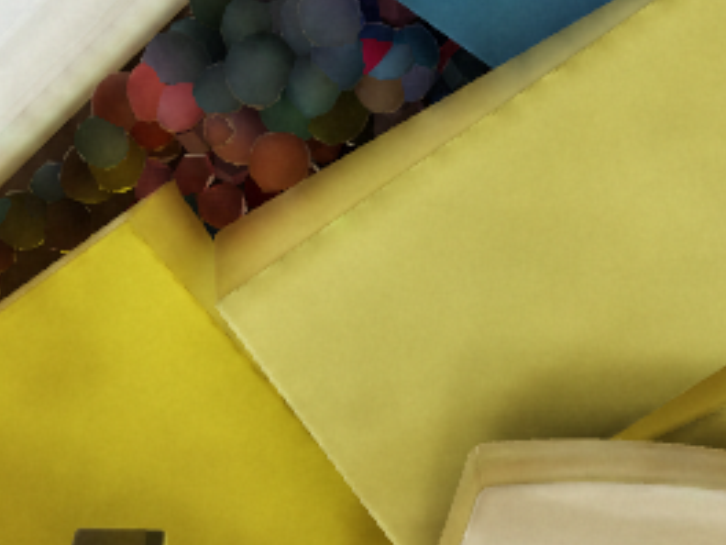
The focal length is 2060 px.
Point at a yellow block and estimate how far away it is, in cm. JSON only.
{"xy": [479, 254], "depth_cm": 16.9}
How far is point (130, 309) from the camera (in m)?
0.176
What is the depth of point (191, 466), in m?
0.186
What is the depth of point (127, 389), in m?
0.181
